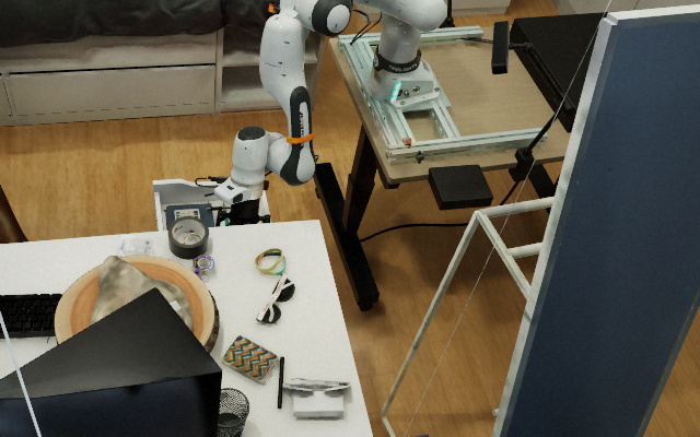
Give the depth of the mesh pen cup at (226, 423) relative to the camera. 1.68 m
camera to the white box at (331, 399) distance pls 1.73 m
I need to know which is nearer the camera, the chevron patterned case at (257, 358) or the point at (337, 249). the chevron patterned case at (257, 358)
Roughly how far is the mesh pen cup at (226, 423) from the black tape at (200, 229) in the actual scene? 0.51 m
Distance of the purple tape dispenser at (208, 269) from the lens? 1.91 m
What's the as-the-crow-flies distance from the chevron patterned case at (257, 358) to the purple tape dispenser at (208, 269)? 0.26 m
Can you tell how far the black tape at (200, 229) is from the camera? 1.98 m
